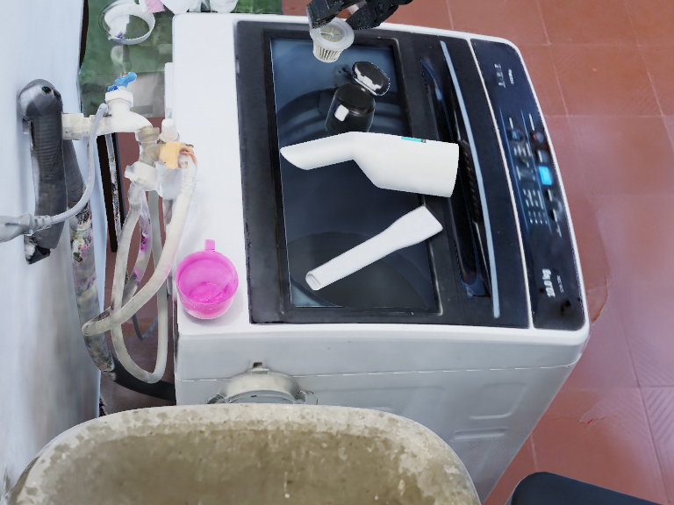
How distant is the black dust cup at pixel (345, 104) from point (195, 480), in feet? Round it.
Answer:
2 ft
The inlet hose at pixel (116, 335) — depth, in feet? Round it.
Answer:
5 ft
how far between point (426, 397) and point (199, 90)
Give it in feet. Round it.
Answer:
2 ft
Guess how far the white crevice nozzle at pixel (379, 246) is from the lens. Give it in feet. Round it.
Answer:
5 ft
Which is at a greater distance from the camera, point (46, 160) or the black dust cup at pixel (345, 104)?
Answer:
The black dust cup at pixel (345, 104)
